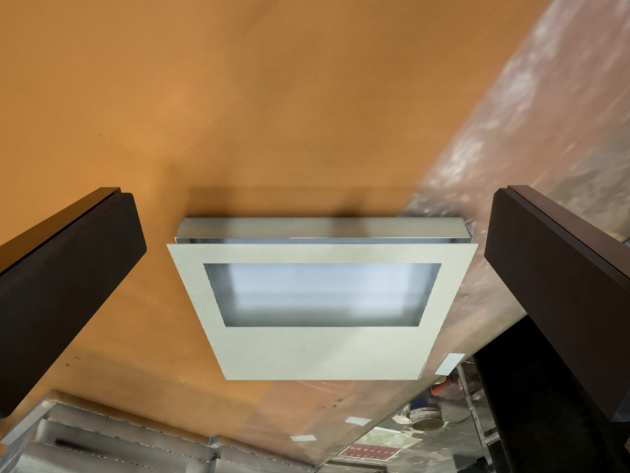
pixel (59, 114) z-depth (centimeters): 14.0
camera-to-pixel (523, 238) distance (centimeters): 6.4
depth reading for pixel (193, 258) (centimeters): 15.9
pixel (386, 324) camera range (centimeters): 22.5
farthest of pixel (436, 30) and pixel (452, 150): pixel (452, 150)
